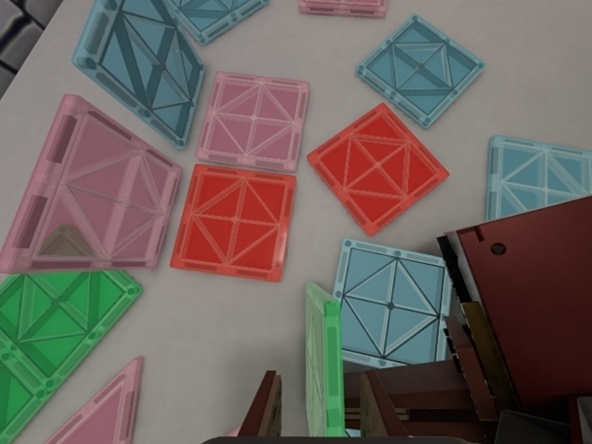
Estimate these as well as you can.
**To center the red square tile @ (232,208) on the gripper's axis, what sideways and vertical motion is required?**
left 0.060 meters, then up 0.078 meters

**How far off is the pink square tile @ (232,126) from the hand's fingertips?**
0.174 meters

**Please tell me how far I should go up or down in the tool frame to center on the blue square tile @ (159,88).**
up 0.152 meters

**How far does the TCP still need to travel forward to reach the level of the pink triangle tile @ (104,436)?**
0.052 meters

